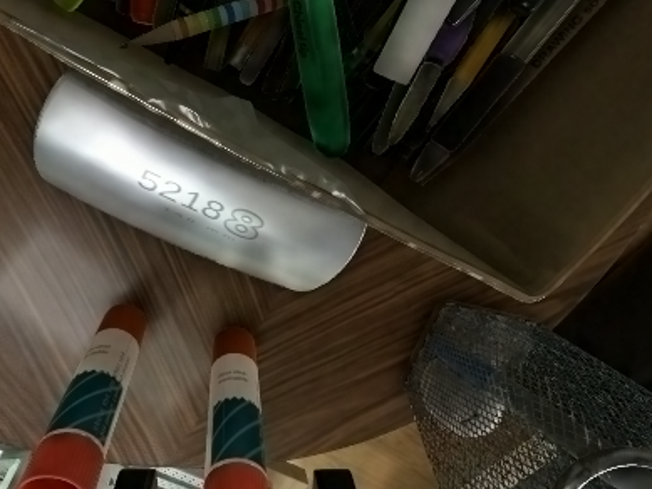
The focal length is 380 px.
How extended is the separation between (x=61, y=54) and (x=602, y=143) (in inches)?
5.92

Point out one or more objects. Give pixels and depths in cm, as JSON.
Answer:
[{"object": "green marker", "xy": [320, 91], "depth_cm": 14.6}, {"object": "clear pen", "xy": [557, 7], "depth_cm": 14.5}]

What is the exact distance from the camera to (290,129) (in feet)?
0.629

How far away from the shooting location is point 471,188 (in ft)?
0.545

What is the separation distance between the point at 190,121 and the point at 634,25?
14.6 cm

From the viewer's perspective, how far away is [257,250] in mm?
188

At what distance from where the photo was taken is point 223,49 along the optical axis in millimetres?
145

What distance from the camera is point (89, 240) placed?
19.2cm

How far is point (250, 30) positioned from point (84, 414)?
0.567 feet

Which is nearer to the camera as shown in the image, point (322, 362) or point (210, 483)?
point (210, 483)

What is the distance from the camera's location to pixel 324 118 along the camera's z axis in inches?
6.12

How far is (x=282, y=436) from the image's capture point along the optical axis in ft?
0.946

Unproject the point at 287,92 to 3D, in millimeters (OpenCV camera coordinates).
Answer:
(-22, -70, 165)

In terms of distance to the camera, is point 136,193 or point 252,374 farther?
point 252,374

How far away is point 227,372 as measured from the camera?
20.4cm

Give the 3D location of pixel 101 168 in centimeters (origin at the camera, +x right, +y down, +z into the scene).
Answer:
(-10.3, -3.4, 14.8)

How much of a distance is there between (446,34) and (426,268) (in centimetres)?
14.1
